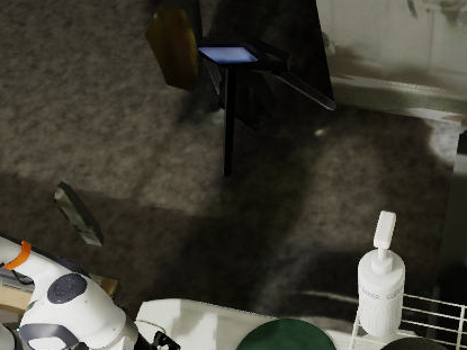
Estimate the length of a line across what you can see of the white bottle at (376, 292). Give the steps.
Physical size: about 7.3 cm
Edge pixels: (358, 292), (403, 292)
Size in the image = 403 - 358 = 45 px
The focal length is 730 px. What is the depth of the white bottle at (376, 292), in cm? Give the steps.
Depth = focal length * physical size / size in the image = 730 * 7.3 / 45 = 118.4 cm
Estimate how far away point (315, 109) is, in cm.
329.8
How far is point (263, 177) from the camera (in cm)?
311.1
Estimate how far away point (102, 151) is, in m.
3.249
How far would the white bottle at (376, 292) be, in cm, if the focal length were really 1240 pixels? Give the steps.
Depth = focal length * physical size / size in the image = 1240 * 7.3 / 45 = 201.2 cm
